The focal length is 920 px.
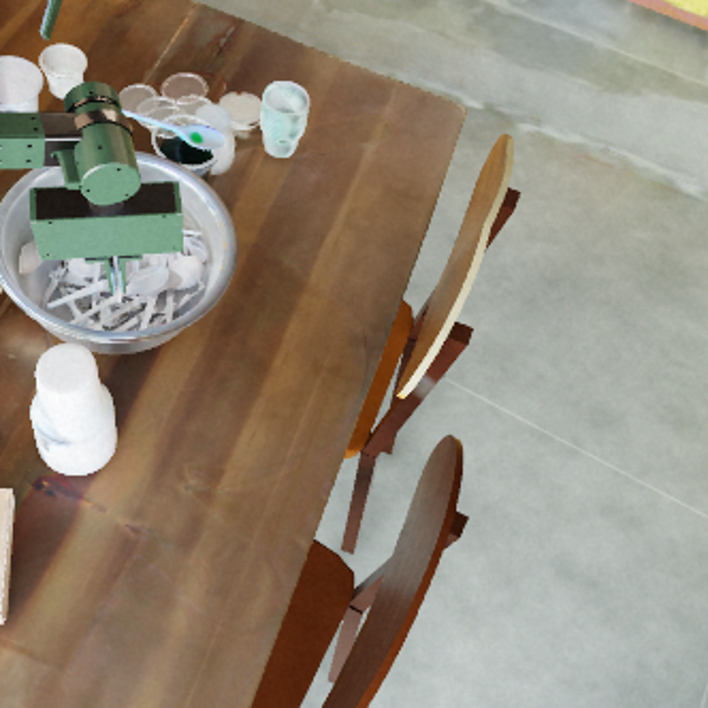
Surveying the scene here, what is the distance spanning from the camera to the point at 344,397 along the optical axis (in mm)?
1243

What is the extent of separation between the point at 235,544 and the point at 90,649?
207 millimetres

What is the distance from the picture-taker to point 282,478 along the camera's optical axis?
1162 mm

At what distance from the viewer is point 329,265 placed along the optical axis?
1.353 m

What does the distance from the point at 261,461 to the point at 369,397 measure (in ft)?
1.389

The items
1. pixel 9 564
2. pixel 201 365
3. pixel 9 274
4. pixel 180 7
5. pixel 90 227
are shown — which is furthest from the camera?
pixel 180 7

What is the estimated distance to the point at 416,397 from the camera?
4.422ft

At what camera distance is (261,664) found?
3.397 ft

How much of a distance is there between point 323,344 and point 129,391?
0.274 m

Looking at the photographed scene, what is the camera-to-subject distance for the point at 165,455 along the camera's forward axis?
114.6 centimetres

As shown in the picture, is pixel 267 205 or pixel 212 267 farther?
pixel 267 205

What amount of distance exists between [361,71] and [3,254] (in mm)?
724

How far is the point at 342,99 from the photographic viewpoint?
1.533 metres

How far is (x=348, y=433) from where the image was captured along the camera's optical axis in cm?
121.5

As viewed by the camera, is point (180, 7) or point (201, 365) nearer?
point (201, 365)

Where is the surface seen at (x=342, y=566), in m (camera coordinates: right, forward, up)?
(-0.019, 1.395, -0.327)

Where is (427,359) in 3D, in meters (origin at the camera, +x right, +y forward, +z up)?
(0.091, 1.155, -0.008)

